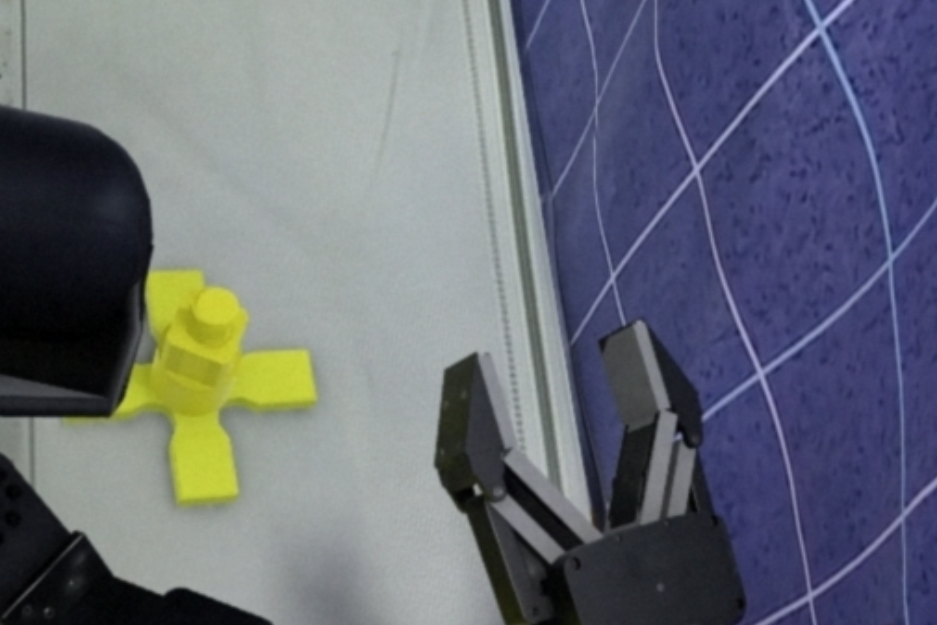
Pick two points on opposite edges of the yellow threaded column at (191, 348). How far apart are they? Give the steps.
Physical size ≈ 4.0 cm
Edge pixels: (159, 341), (240, 361)
Size in pixels = √((240 - 159)² + (361 - 341)²) = 83 px
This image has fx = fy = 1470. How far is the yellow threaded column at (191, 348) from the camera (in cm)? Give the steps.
Depth = focal length · physical size / size in pixels = 1470 · 4.0 / 83 = 70.8 cm
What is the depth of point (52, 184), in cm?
47.5
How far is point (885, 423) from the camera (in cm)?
56.5
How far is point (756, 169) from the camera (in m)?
0.64
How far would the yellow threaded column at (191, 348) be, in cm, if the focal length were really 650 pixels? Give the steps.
Depth = focal length · physical size / size in pixels = 650 · 4.0 / 83 = 31.3 cm
